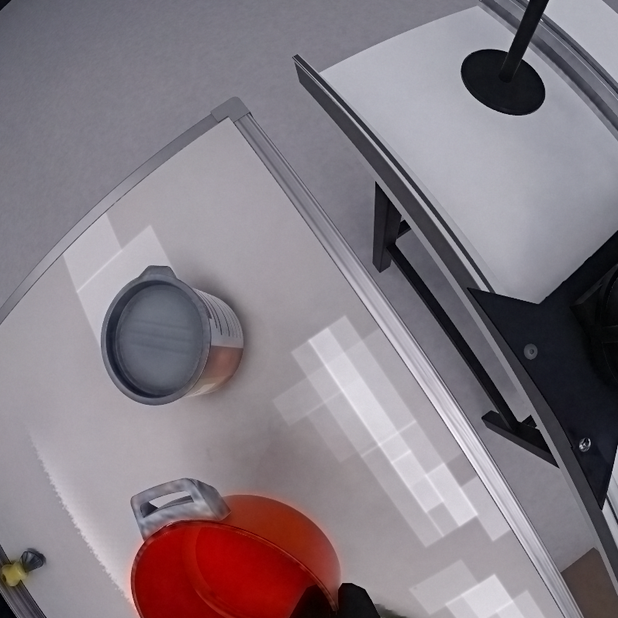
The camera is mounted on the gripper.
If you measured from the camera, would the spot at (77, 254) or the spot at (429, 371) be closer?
spot at (429, 371)
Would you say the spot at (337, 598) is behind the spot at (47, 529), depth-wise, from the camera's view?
No.
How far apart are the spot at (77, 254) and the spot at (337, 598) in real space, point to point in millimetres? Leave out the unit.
291
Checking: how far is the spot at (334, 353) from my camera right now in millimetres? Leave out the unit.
226
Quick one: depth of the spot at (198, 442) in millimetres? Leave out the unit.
232
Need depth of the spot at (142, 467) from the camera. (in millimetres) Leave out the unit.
236
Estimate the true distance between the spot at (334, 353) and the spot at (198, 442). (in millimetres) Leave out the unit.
106
